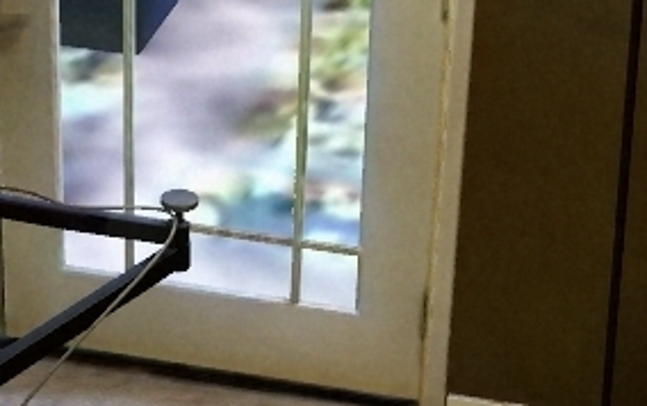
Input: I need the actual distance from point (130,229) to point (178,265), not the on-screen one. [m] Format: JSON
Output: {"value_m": 0.08}
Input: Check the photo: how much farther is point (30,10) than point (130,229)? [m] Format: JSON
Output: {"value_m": 1.47}
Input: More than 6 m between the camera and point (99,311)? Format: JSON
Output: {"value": false}
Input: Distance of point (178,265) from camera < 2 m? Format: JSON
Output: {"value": false}
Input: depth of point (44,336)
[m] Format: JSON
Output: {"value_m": 2.48}
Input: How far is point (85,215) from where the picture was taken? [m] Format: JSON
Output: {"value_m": 2.67}
